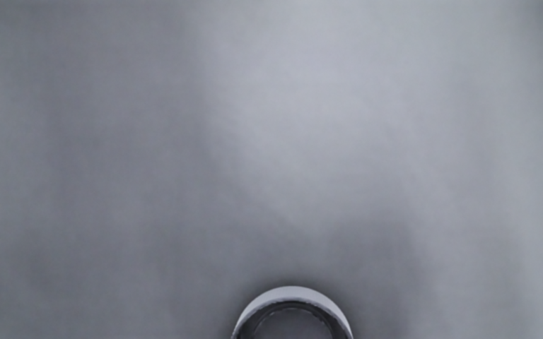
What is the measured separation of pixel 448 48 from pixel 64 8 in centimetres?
10.1

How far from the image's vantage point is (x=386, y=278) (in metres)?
0.141

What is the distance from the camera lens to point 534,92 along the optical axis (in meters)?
0.141

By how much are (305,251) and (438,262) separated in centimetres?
3.4

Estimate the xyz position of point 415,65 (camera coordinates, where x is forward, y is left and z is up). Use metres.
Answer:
(0.142, -0.037, 0.027)

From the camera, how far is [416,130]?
142 millimetres

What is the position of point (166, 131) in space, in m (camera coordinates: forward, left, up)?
(0.143, 0.027, 0.010)

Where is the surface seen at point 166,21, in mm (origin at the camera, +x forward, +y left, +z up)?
(144, 27, 39)

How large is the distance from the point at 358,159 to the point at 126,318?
0.073 m

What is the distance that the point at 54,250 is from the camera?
14.4 cm

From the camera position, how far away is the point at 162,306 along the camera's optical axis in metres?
0.143

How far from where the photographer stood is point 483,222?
141mm

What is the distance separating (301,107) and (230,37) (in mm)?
26

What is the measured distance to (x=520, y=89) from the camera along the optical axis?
0.141 m

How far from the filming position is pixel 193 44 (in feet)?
0.470

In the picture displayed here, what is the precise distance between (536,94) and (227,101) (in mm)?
79

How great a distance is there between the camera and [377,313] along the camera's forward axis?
141mm
